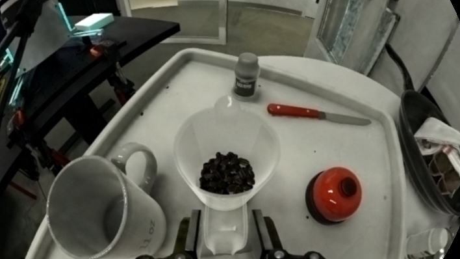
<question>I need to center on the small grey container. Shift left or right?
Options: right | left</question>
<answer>right</answer>
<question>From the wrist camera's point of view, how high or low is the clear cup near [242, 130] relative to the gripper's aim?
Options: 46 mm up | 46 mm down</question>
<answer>46 mm up</answer>
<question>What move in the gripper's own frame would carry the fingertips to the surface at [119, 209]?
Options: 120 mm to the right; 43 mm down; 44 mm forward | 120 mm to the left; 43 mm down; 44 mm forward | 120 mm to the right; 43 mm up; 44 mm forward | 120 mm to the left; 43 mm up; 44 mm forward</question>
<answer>120 mm to the left; 43 mm down; 44 mm forward</answer>
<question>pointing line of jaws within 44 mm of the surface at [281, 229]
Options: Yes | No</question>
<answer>No</answer>
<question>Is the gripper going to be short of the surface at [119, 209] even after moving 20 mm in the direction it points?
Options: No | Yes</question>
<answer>Yes</answer>
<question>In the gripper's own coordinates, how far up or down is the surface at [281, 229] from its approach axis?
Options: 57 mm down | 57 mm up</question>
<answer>57 mm down</answer>
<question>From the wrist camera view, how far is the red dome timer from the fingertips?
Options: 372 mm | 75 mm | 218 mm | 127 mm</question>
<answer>127 mm</answer>
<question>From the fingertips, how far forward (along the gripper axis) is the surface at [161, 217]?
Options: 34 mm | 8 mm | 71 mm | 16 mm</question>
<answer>34 mm</answer>
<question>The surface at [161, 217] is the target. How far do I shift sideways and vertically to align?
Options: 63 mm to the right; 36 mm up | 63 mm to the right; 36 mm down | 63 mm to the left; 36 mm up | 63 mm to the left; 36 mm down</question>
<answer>63 mm to the left; 36 mm down</answer>
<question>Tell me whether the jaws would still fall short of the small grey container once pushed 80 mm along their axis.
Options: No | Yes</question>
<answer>Yes</answer>
